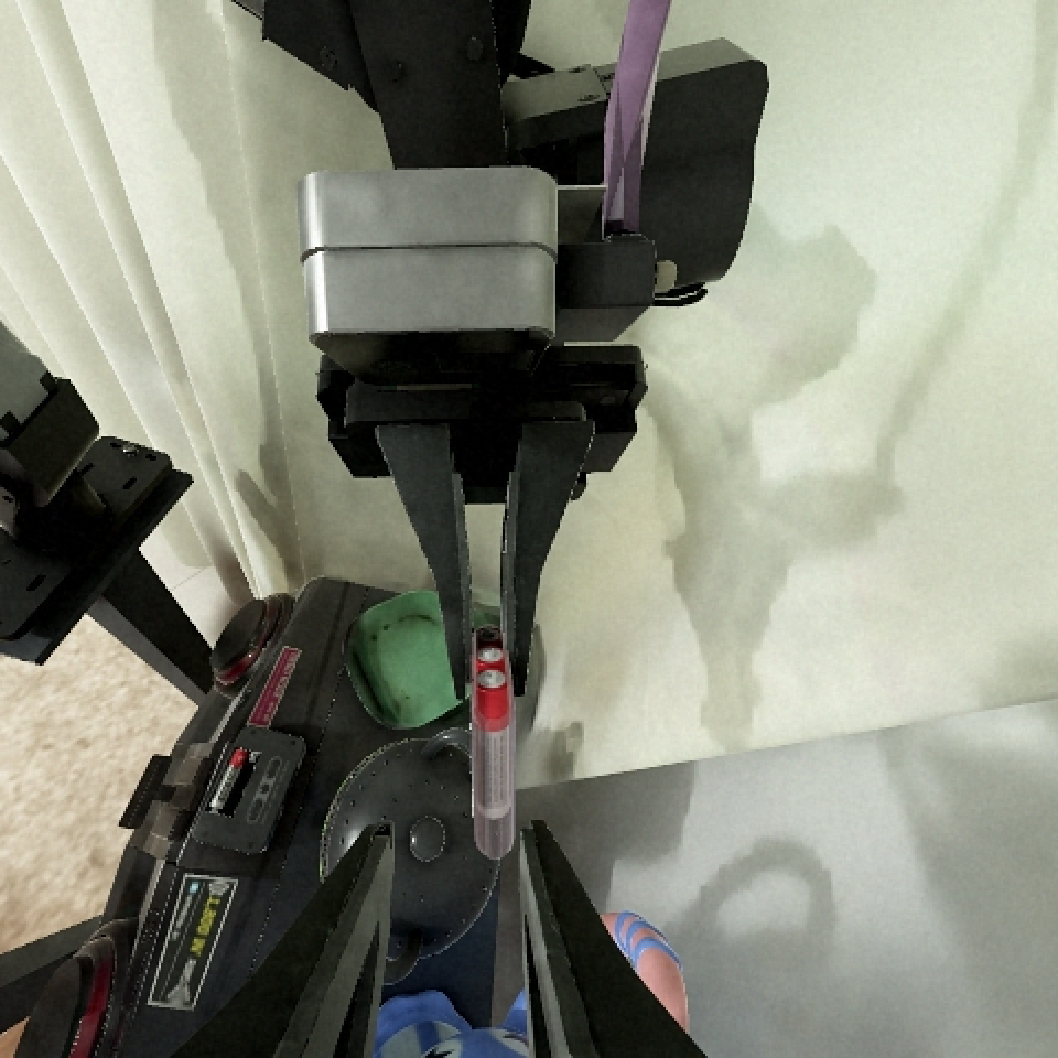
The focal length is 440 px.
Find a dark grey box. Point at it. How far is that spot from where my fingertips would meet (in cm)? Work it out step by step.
Where the fingertips would meet: at (456, 849), depth ≈ 8.6 cm
Dark grey box: at (267, 757), depth ≈ 38.2 cm
Forward = object depth - fingertip depth = 38.2 - 8.6 = 29.6 cm
Right of the fingertips ≈ -18.1 cm
Down from the fingertips ≈ 13.7 cm
Straight-line distance = √(forward² + right² + down²) = √(29.6² + (-18.1)² + 13.7²) = 37.3 cm
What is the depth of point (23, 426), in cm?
26.7
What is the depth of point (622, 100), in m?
0.08
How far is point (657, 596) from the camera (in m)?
0.35
